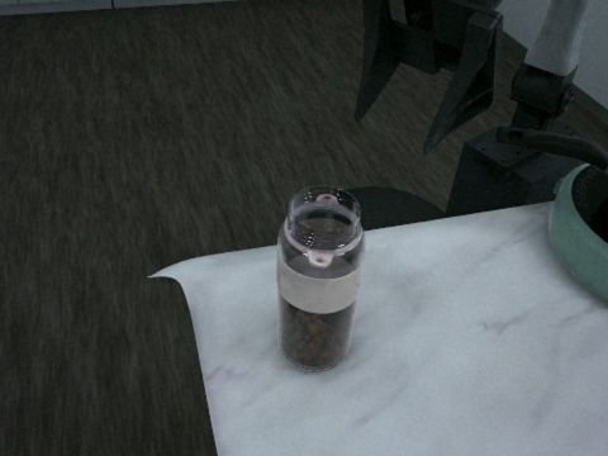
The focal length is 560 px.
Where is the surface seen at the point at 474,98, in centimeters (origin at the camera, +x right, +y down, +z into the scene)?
(14.8, -11.3, 48.0)

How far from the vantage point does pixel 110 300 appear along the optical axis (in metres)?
1.589

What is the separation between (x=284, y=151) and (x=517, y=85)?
1390mm

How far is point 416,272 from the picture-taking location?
71.1 centimetres

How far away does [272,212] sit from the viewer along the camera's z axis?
74.74 inches

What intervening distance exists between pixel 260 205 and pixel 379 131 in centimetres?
68.4

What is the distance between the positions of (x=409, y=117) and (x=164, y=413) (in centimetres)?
160.9

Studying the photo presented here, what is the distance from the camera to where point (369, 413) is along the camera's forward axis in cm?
56.4

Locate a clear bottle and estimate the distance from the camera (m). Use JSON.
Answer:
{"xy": [335, 262], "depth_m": 0.484}

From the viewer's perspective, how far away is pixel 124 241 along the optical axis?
1.768m

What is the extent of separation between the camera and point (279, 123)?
7.595ft

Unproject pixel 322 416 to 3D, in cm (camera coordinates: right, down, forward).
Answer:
(1.9, 18.9, 56.0)

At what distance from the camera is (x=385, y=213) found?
62.07 inches

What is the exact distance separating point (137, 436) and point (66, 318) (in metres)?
0.425

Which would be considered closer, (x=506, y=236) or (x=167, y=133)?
(x=506, y=236)

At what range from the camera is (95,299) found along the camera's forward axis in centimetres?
159.1

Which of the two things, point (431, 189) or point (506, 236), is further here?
point (431, 189)

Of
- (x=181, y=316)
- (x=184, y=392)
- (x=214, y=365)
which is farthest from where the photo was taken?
(x=181, y=316)
